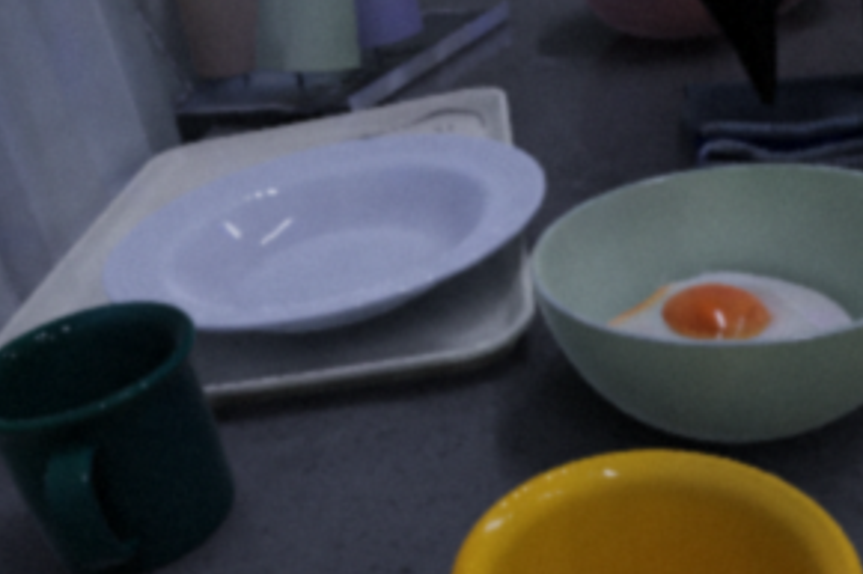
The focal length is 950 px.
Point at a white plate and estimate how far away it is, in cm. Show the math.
Location: (385, 251)
Edge pixels: (104, 292), (544, 182)
Span in the image = √((544 - 104)² + (292 - 182)²) = 454 px
Actual span ≈ 21.6 cm
Distance from the camera = focal length · actual span / span in the image = 950 · 21.6 / 454 = 45.2 cm
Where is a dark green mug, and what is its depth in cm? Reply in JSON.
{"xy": [141, 456], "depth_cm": 30.5}
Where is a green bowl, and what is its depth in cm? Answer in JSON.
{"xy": [831, 224], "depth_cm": 36.2}
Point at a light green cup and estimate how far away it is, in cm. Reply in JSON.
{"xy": [322, 37], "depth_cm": 73.4}
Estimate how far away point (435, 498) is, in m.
0.332
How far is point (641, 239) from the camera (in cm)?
38.5
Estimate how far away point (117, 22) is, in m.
0.748
